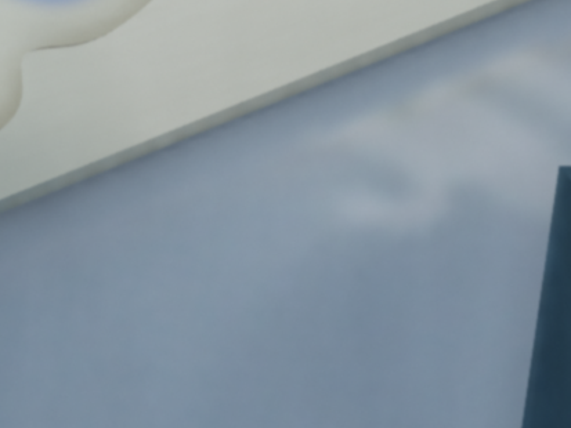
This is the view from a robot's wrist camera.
| the spot at <333, 75> z distance from camera (cm) | 9 |
| measured depth of the spot at <108, 123> (cm) | 9 |
| the spot at <313, 24> depth from viewpoint (cm) | 9 |
| estimated depth of the spot at <161, 15> (cm) | 9 |
